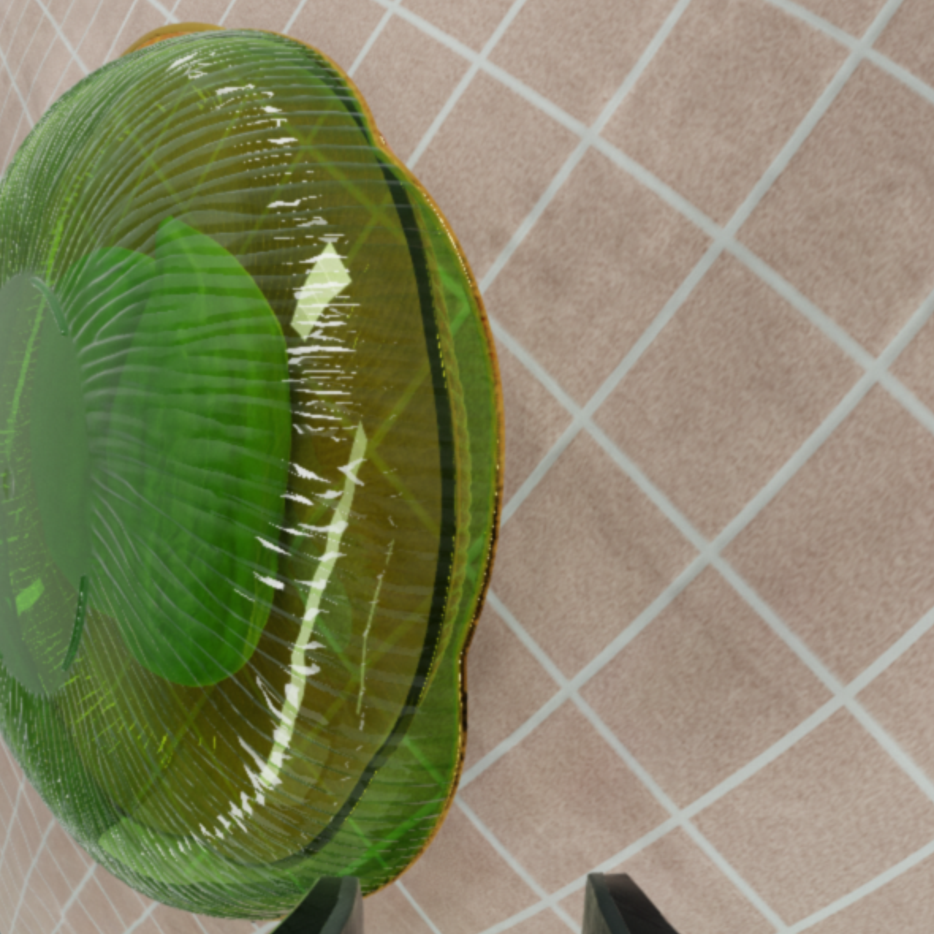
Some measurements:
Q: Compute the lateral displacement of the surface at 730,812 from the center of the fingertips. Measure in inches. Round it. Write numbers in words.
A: right two inches
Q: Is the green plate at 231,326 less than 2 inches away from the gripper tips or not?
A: no
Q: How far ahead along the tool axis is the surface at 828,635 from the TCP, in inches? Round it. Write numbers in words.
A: one inch
